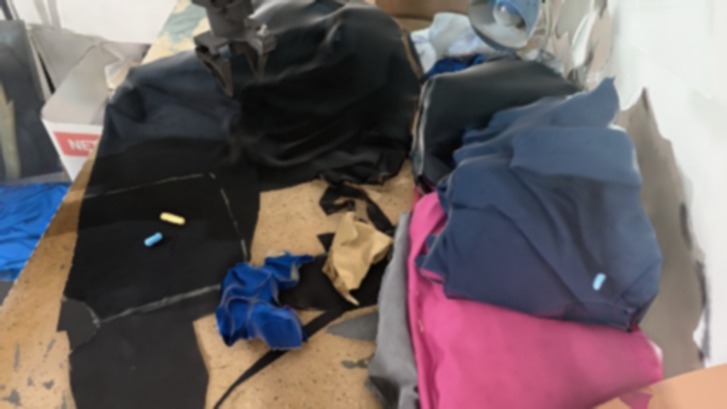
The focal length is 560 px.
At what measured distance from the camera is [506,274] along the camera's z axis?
66.6 centimetres

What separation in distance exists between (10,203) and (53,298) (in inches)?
48.69

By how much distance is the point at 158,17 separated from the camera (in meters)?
1.94

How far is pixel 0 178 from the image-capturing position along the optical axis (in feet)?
5.80

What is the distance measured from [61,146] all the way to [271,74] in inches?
32.83

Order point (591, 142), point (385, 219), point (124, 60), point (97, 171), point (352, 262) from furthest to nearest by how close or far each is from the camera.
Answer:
1. point (124, 60)
2. point (97, 171)
3. point (385, 219)
4. point (352, 262)
5. point (591, 142)

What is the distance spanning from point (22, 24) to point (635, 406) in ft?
6.68

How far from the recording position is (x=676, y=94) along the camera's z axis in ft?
2.46

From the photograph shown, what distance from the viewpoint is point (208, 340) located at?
0.76 meters

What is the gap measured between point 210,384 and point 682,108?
2.318 feet

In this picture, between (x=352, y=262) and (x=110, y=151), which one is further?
(x=110, y=151)

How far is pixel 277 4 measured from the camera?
121.0cm

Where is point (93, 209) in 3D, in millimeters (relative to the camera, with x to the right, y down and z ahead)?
(-441, 8, 913)

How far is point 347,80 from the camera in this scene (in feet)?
3.39

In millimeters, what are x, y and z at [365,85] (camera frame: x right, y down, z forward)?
(4, -220, 1037)

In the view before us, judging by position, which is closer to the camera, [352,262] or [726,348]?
[726,348]

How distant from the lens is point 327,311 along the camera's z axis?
0.79 m
